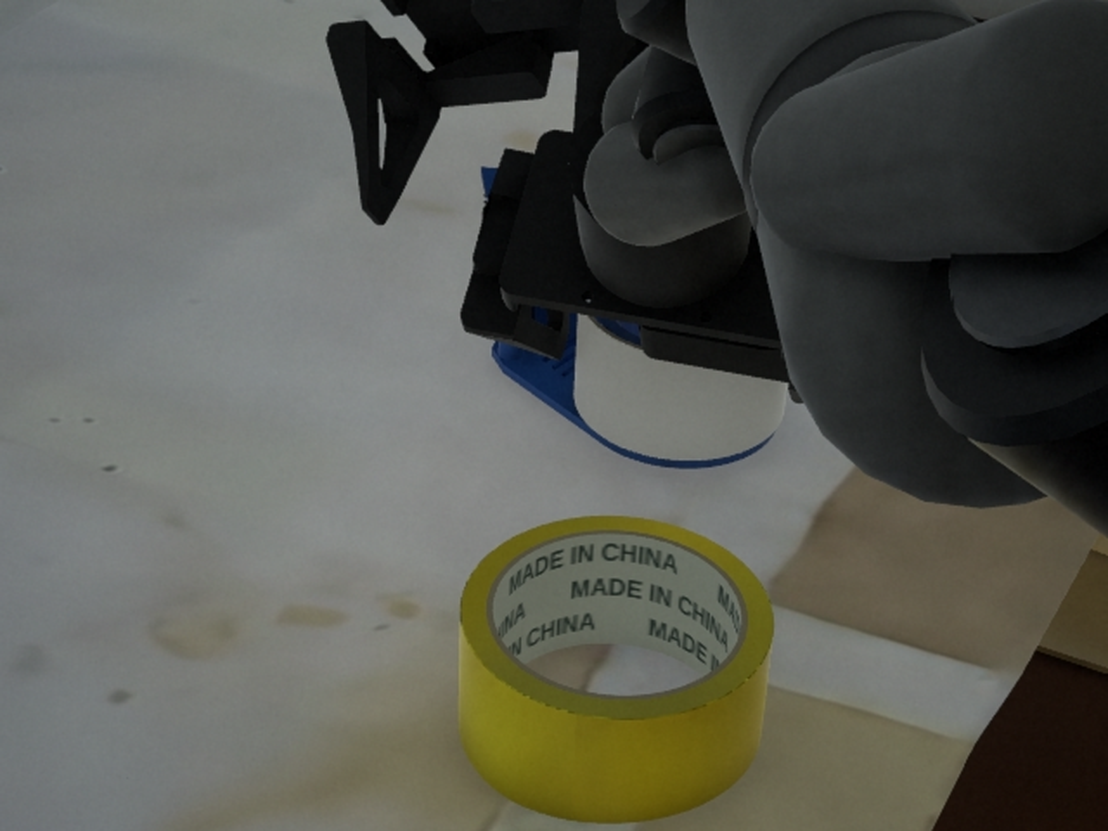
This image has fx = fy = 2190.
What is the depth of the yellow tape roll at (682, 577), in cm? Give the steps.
Actual size ≈ 9.3 cm
Edges: (459, 669), (768, 669)
Size in the image = 768 - 459 = 309 px
Depth = focal length * actual size / size in the image = 2190 * 9.3 / 309 = 65.9 cm
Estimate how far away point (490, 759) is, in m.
0.66
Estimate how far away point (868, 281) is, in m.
0.36
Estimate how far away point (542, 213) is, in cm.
73.7
